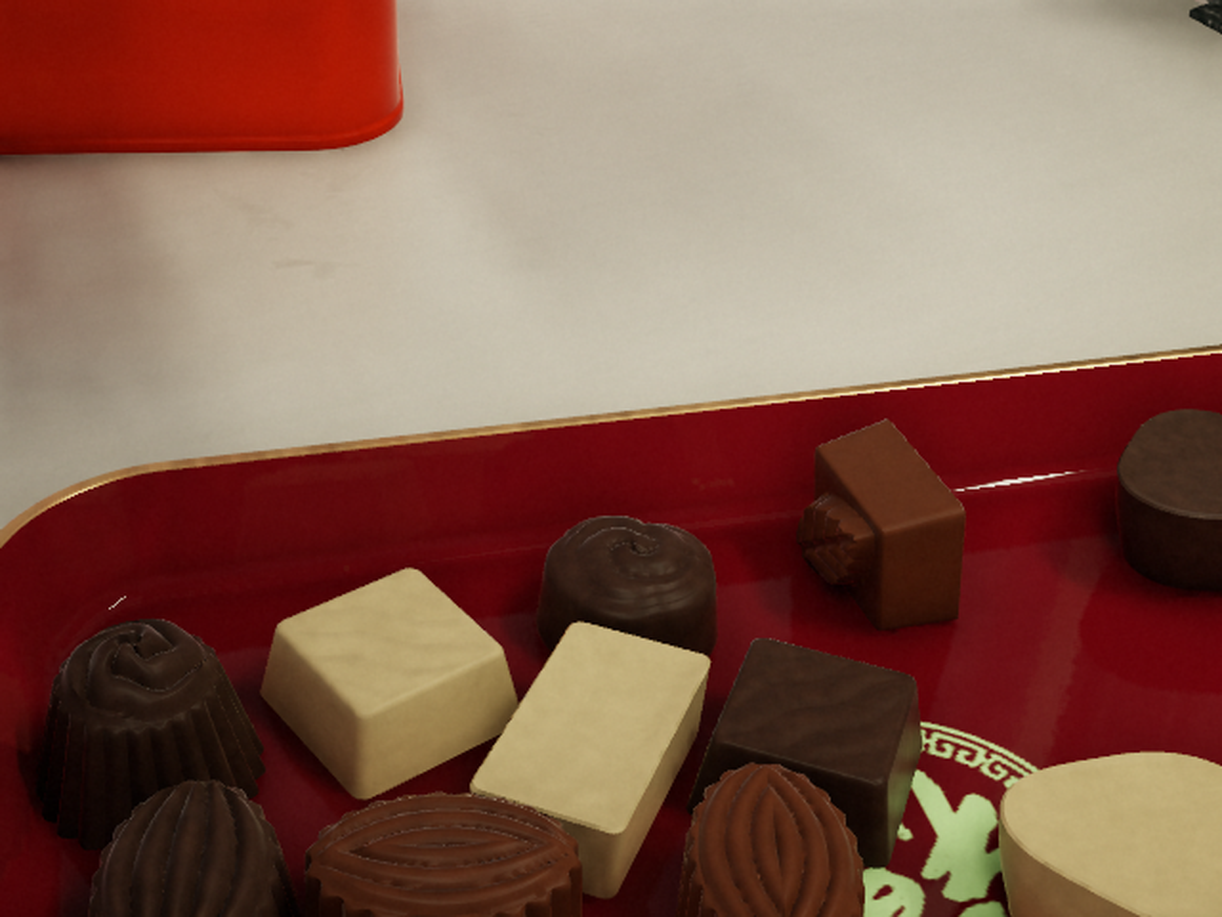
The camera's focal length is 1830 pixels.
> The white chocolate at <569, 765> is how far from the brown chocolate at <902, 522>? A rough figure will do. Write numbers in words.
Seven centimetres
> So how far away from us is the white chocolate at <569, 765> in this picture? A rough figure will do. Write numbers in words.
Twenty-four centimetres
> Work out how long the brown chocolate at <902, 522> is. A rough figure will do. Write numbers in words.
Three centimetres
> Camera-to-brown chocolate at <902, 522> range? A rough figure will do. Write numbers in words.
Twenty-seven centimetres
